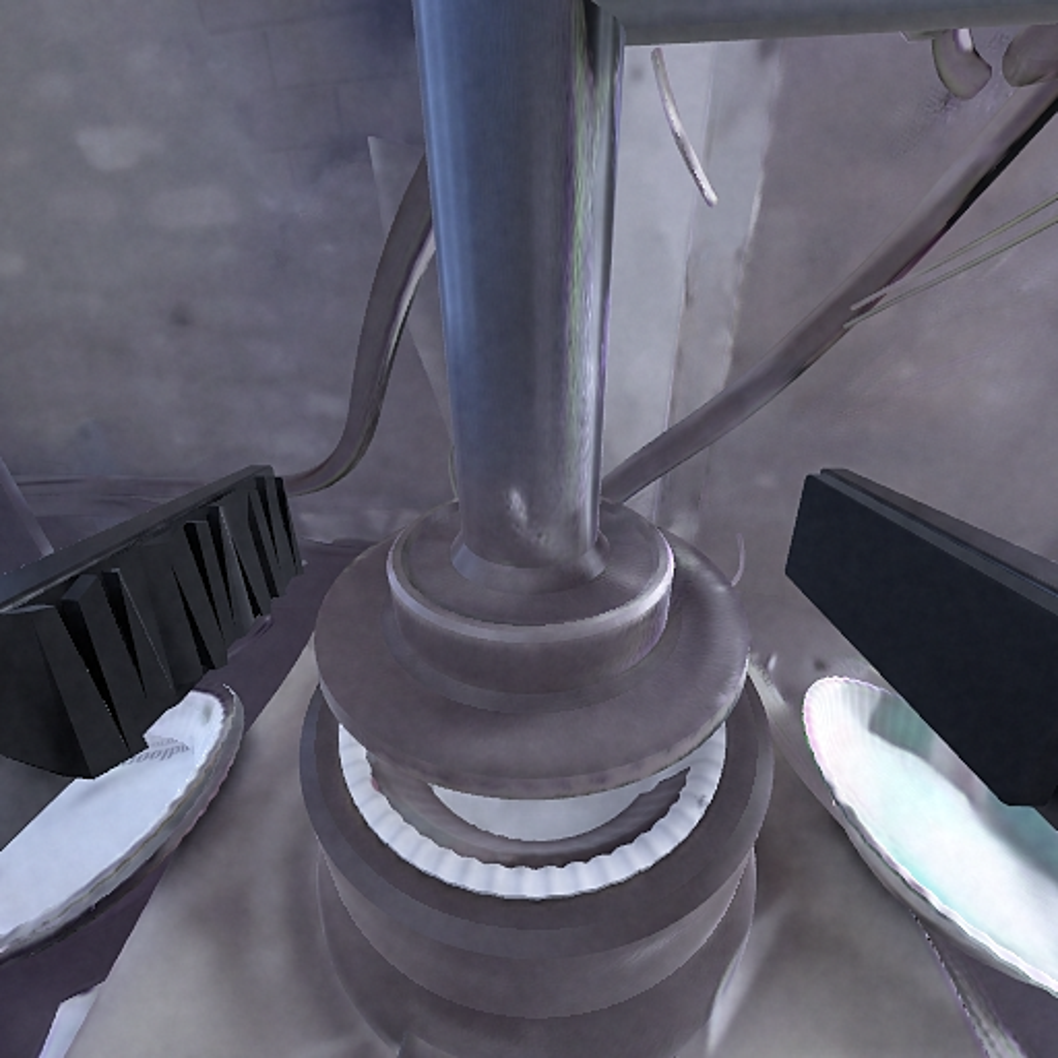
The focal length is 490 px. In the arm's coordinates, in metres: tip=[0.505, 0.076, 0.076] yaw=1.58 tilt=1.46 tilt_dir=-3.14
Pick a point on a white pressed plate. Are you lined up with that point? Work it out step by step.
White pressed plate: pixel (552, 879)
Spot straight below the gripper: (540, 793)
Error right in the picture ≈ 0.004 m
Error up in the picture ≈ 0.003 m
Picture right, in the arm's axes = (cos(yaw), sin(yaw)) = (cos(1.58), sin(1.58)) = (-0.009, 1.000)
Picture up, in the arm's axes = (-sin(yaw), cos(yaw)) = (-1.000, -0.009)
Move = error right * picture right + error up * picture up = 0.004 * (-0.009, 1.000) + 0.003 * (-1.000, -0.009) = (-0.003, 0.004) m
Target = tip + move = (0.505, 0.076) + (-0.003, 0.004) = (0.502, 0.080) m
Distance to move = sqrt((-0.003)^2 + 0.004^2) = 0.005 m
Lined up (within 0.02 m)? 0.005 < 0.02, so yes
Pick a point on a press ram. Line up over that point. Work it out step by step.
Press ram: pixel (538, 633)
Spot straight below the gripper: (540, 793)
Error right in the picture ≈ -0.001 m
Error up in the picture ≈ 0.030 m
Picture right, in the arm's axes = (cos(yaw), sin(yaw)) = (cos(1.58), sin(1.58)) = (-0.009, 1.000)
Picture up, in the arm's axes = (-sin(yaw), cos(yaw)) = (-1.000, -0.009)
Move = error right * picture right + error up * picture up = -0.001 * (-0.009, 1.000) + 0.030 * (-1.000, -0.009) = (-0.030, -0.001) m
Target = tip + move = (0.505, 0.076) + (-0.030, -0.001) = (0.475, 0.075) m
Distance to move = sqrt((-0.030)^2 + (-0.001)^2) = 0.030 m
Already lined up (within 0.02 m)? 0.030 >= 0.02, so no
